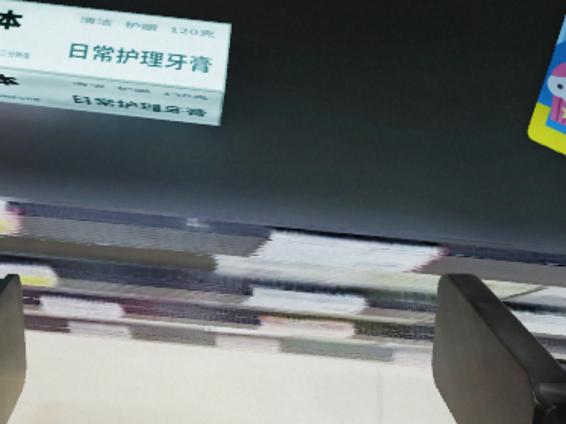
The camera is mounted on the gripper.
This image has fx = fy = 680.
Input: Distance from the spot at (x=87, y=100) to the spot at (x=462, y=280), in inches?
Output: 11.4
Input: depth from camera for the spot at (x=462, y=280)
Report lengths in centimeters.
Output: 11.9
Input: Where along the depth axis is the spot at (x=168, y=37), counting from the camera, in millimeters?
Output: 346
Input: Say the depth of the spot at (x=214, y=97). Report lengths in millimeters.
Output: 349
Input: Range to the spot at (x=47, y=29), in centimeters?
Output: 33.7
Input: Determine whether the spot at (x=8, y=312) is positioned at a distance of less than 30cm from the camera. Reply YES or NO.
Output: YES
